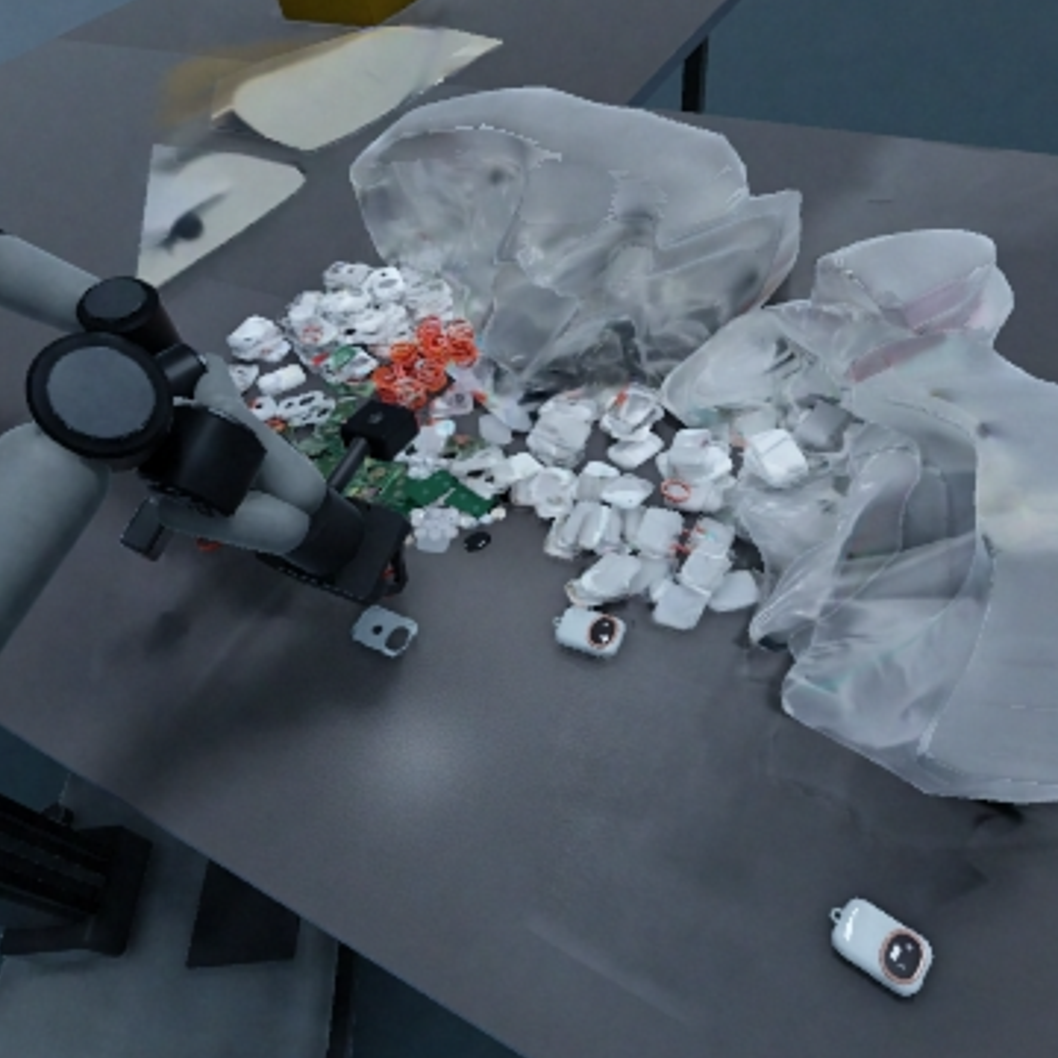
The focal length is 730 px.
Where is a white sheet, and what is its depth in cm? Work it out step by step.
Position in the image: (295, 113)
Edges: (219, 129), (491, 38)
Apparent size = sqrt((491 - 219)**2 + (129 - 38)**2) = 287 px
True size ~ 55.6 cm
Distance = focal length * true size / apparent size = 730 * 55.6 / 287 = 141.4 cm
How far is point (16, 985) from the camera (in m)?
0.988
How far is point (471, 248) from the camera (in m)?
0.881
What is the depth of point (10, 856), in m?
0.841
